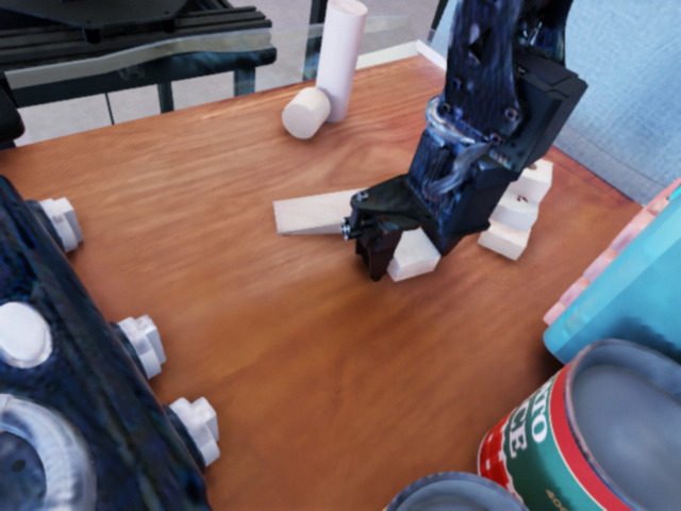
How far does the surface at (443, 286) lie from the point of view of this shot in inches? No need to be exact. Answer in JSON. Answer: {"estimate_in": 11}
What distance separates the tall cylinder at (346, 15) from the camera in inches? No need to be exact. Answer in JSON. Answer: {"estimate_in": 13}
What's the camera depth reading for the stove knob at (203, 427) in inches? No need to be exact. Answer in JSON. Answer: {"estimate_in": 7}
